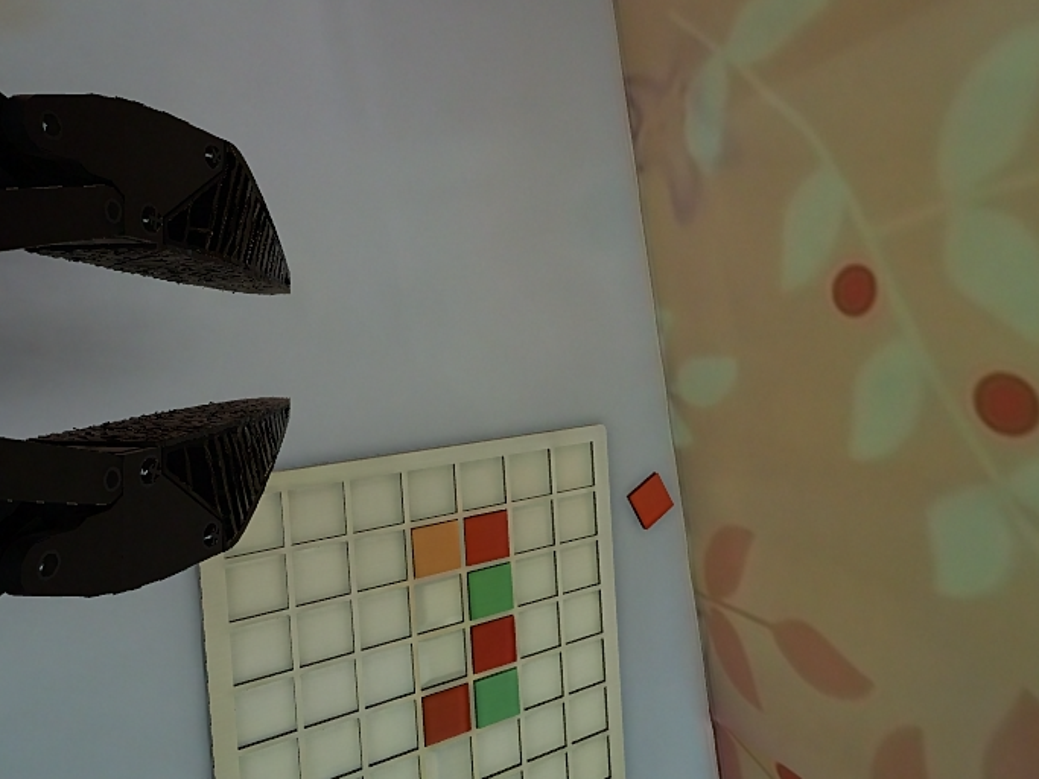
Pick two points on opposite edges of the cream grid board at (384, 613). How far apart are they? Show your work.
Physical size ≈ 22.1 cm
Edges: (204, 623), (615, 601)
Size in pixels = sqrt((615 - 204)^2 + (623 - 601)^2) = 412 px
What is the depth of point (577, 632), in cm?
41.5
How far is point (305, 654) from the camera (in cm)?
33.9
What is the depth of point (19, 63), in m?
0.288
